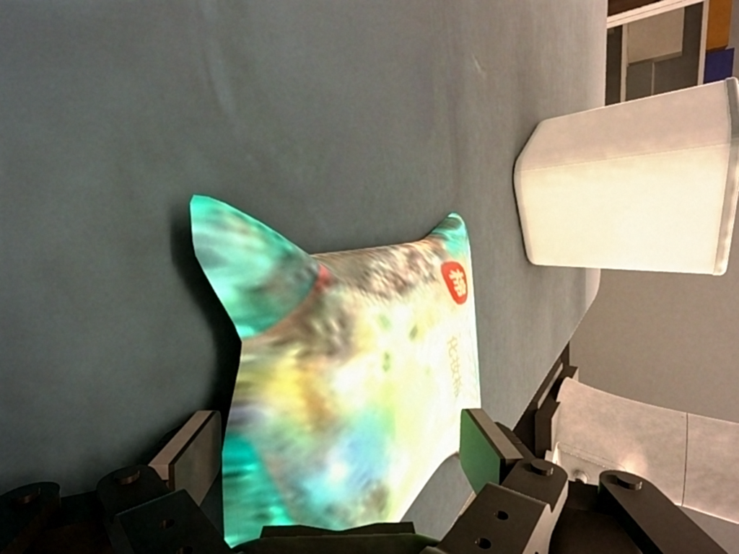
In the wrist camera image, what side-to-side and up-down translation aligns the tool tip with the white bin at (677, 166)?
Answer: Right 25.6 cm, up 13.0 cm.
gripper pushed 7.2 cm where it points... still short of the white bin at (677, 166)?
Answer: Yes.
